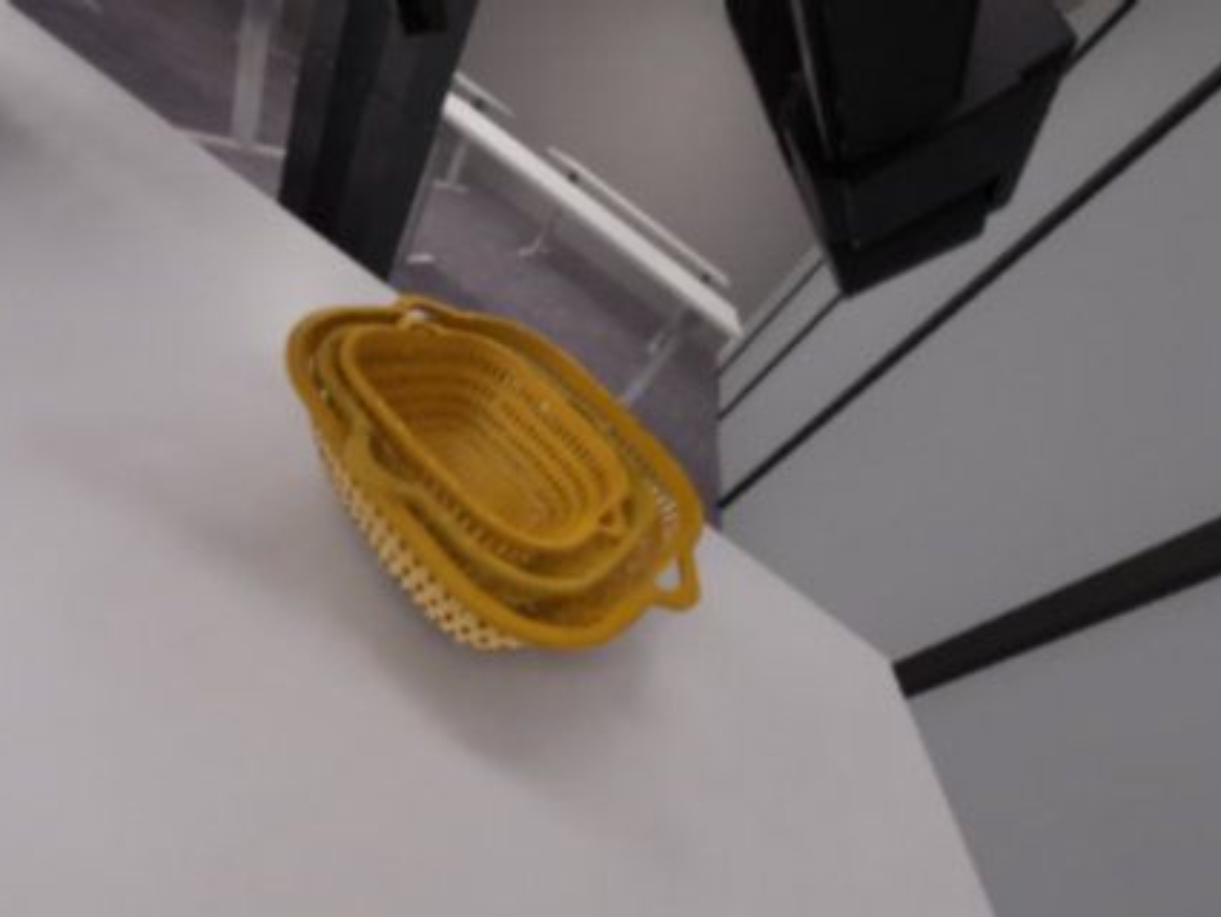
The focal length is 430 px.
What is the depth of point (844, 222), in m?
0.28
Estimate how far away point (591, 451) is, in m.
0.27
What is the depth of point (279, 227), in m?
0.37
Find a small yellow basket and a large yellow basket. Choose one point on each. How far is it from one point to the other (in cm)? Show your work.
Small yellow basket: at (391, 419), depth ≈ 15.6 cm
Large yellow basket: at (566, 637), depth ≈ 14.0 cm
Gap across the image ≈ 9.6 cm
Depth gap = 15.6 - 14.0 = 1.6 cm
Straight-line distance = √(gap across the image² + depth gap²) = √(9.6² + 1.6²) = 9.7 cm
